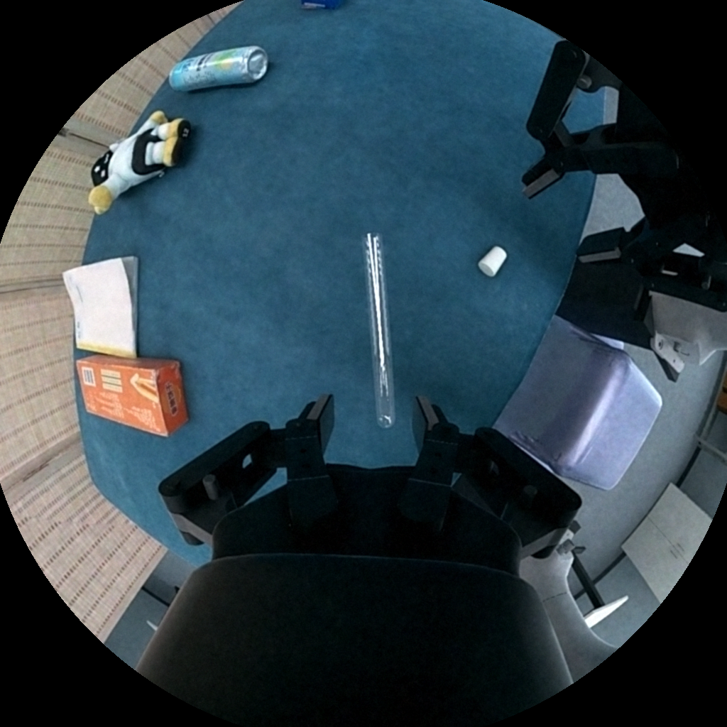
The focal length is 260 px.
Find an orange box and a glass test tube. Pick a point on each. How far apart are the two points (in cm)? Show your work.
Orange box: at (156, 395), depth ≈ 24.2 cm
Glass test tube: at (382, 340), depth ≈ 24.5 cm
Offset across the image ≈ 26.8 cm
Depth offset = 24.5 − 24.2 = 0.3 cm
Distance = √(offset across the image² + depth offset²) = √(26.8² + 0.3²) = 26.8 cm
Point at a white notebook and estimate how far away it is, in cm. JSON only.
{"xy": [100, 330], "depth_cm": 27.0}
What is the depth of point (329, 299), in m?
0.258
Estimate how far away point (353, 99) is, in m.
0.194
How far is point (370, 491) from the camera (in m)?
0.072
